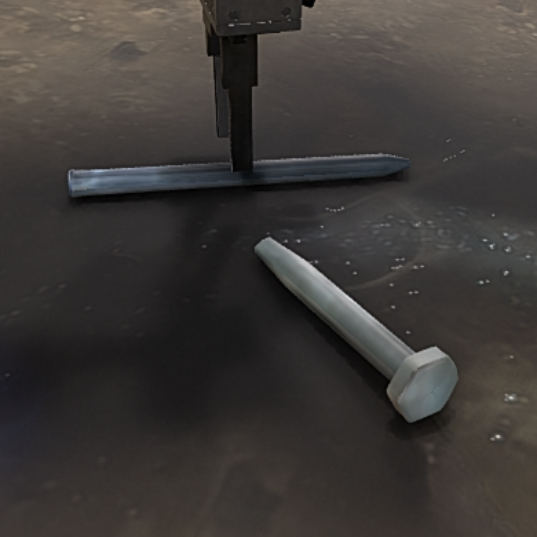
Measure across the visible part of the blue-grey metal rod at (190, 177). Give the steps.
True span ≈ 21.4 cm
Endpoints: (69, 184), (410, 166)
Span in the image = √((410 - 69)² + (184 - 166)²) = 341 px
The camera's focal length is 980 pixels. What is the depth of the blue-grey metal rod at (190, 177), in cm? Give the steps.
Distance from the camera = focal length × true span / span in the image = 980 × 21.4 / 341 = 61.5 cm
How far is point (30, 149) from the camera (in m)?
0.629
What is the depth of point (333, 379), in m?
0.475
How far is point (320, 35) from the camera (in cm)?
86.1
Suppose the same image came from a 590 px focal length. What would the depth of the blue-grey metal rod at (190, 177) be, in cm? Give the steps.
Distance from the camera = focal length × true span / span in the image = 590 × 21.4 / 341 = 37.0 cm
